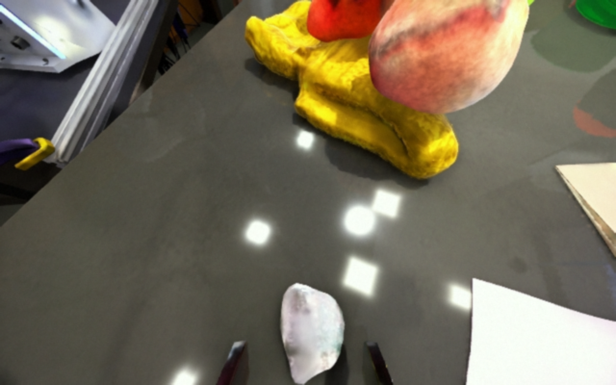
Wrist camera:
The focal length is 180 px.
- Which direction along the image's vertical axis must the gripper shift to point at pixel [594, 170]? Answer in a sentence.
- The gripper, to aim squarely at pixel [594, 170], must move in the image up.
- How far must I translate sideways so my jaws align with the whitish crumpled scrap near [307, 314]? [cm] Answer in a sentence.
- For the fingers to line up with the whitish crumpled scrap near [307, 314], the hand should shift 0.1 centimetres right.
- The gripper needs to line up with pixel [537, 312]; what side-to-side move does that take? [cm] Answer in a sentence.
- The left/right gap between the gripper fingers and pixel [537, 312] measures 16.4 centimetres right.
- If the end effector should aim straight at pixel [512, 29], what in-plane move is needed? [cm] Answer in a sentence.
- In its own frame, the gripper should go toward pixel [512, 29] by 10.6 centimetres right and 16.8 centimetres up.
- how far is pixel [594, 170] off the gripper centerline, left or right? [cm] Answer in a sentence.
- The lateral offset of pixel [594, 170] from the gripper fingertips is 27.1 centimetres right.
